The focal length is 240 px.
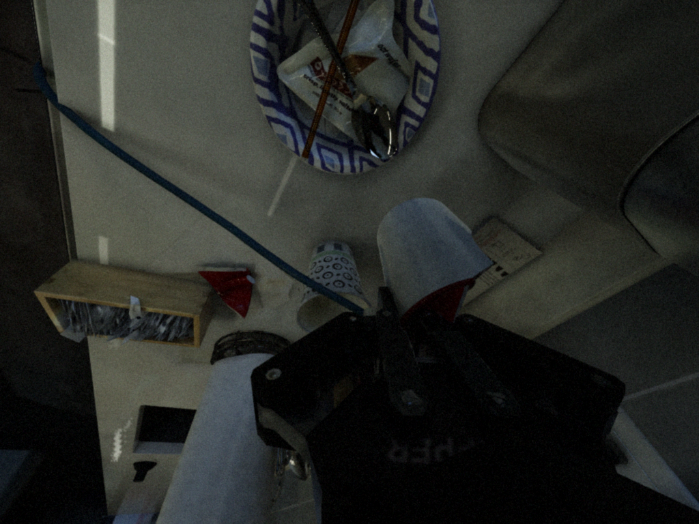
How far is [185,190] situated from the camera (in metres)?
0.277

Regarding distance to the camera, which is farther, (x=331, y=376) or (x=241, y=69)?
(x=241, y=69)

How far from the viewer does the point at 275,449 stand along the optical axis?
384mm

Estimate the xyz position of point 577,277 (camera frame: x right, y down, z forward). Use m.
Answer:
(0.310, 0.021, 0.328)

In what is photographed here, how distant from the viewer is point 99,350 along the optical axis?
46.8cm

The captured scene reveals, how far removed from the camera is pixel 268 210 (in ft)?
0.993

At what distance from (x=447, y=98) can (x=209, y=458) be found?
52.4cm

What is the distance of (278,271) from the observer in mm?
370

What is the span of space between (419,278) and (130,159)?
28.0 centimetres

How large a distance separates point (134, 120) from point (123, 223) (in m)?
0.133

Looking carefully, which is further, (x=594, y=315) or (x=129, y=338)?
(x=129, y=338)

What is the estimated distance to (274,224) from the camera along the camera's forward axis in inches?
12.48

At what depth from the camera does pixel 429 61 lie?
7.49 inches

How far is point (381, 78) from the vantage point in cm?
20.2

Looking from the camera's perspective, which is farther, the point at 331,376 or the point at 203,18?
the point at 203,18

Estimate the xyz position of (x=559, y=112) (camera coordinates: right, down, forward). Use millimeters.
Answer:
(146, -103, 167)

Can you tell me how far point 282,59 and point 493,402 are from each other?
0.264 m
